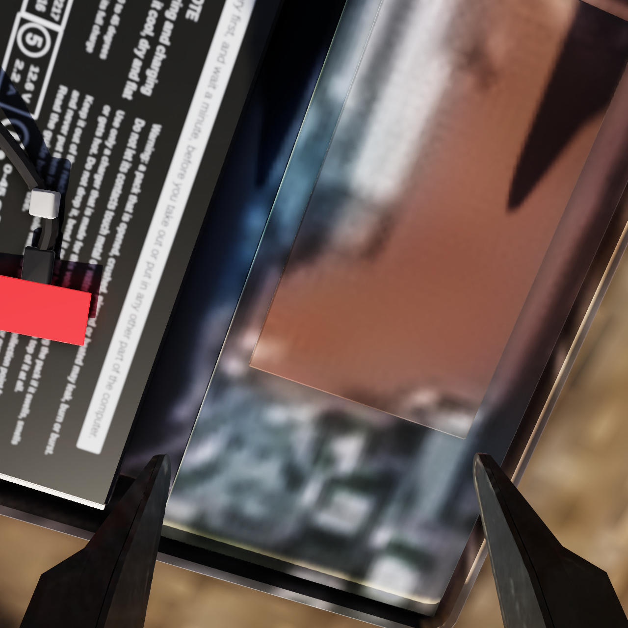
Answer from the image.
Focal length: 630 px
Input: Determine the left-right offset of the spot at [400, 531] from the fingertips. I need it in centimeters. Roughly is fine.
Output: right 2 cm
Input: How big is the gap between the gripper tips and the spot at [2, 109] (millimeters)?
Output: 110 mm
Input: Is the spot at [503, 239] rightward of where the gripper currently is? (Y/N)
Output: Y
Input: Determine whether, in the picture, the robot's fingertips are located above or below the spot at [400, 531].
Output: above
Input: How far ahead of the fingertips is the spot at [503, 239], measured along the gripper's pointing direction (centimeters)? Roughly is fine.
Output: 5 cm
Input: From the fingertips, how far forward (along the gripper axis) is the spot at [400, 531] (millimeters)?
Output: 19 mm
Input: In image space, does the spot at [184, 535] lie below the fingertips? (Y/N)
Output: Y
